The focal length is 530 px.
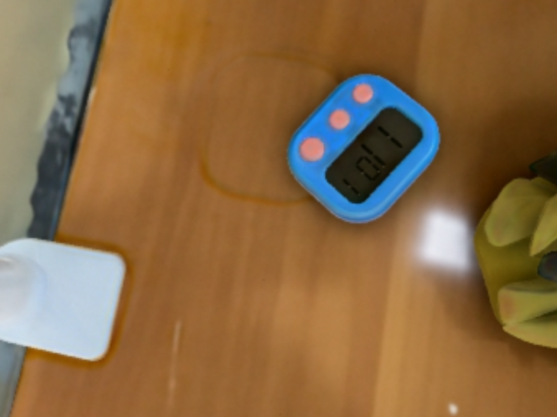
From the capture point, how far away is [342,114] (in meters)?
0.264

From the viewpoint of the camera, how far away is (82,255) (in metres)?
0.288

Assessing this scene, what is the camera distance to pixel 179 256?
28.4 centimetres

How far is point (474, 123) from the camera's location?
270 millimetres

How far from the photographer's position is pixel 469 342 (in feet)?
0.846

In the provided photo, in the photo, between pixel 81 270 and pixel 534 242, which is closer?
pixel 534 242

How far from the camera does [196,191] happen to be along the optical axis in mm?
288

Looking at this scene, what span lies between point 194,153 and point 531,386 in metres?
0.201

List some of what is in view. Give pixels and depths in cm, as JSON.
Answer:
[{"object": "white gooseneck stand", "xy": [78, 324], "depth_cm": 28.3}, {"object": "blue digital timer", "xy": [359, 164], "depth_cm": 26.2}]

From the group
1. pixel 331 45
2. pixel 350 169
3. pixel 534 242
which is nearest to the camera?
pixel 534 242

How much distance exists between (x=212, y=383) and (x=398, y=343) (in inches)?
3.71

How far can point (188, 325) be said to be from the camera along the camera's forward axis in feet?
0.916

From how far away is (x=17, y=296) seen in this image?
0.887ft

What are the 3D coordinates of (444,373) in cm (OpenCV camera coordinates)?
(7.8, 7.7, 25.8)

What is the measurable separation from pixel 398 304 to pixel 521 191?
0.261 ft

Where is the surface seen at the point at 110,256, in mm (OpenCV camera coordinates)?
(-89, 25, 285)
